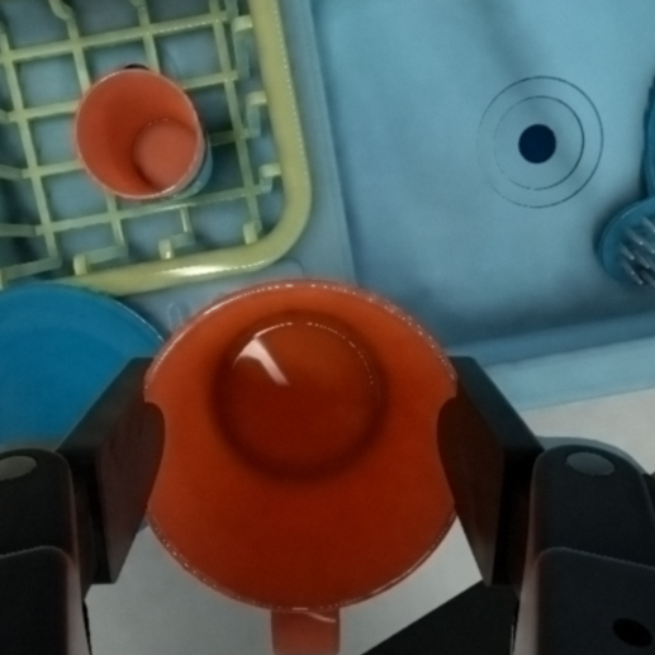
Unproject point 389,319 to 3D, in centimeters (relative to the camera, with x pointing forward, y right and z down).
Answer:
(10.7, 1.1, -0.1)

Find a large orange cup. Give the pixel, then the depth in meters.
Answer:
(318, 411), 0.140 meters

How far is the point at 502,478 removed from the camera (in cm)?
7.8

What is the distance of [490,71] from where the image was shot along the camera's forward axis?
0.27 meters

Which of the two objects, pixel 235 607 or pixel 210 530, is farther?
pixel 235 607

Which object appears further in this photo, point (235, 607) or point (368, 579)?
point (235, 607)

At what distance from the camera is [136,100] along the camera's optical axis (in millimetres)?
211

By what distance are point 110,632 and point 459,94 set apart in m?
0.34

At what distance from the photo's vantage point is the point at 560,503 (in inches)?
2.45

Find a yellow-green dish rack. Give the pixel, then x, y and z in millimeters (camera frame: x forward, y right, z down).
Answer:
[281, 86], at (201, -16, -82)

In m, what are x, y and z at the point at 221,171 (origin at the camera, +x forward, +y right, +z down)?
(0.267, -0.048, -0.070)

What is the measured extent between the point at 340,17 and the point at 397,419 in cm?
20.3

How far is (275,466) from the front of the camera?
0.14 meters

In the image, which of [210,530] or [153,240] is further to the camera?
[153,240]

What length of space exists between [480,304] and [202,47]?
6.73 inches

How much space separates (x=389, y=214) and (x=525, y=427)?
0.20 meters

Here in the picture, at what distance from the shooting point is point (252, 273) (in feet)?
0.70

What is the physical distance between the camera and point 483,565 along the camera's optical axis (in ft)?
0.28

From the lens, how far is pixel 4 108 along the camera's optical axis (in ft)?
0.85
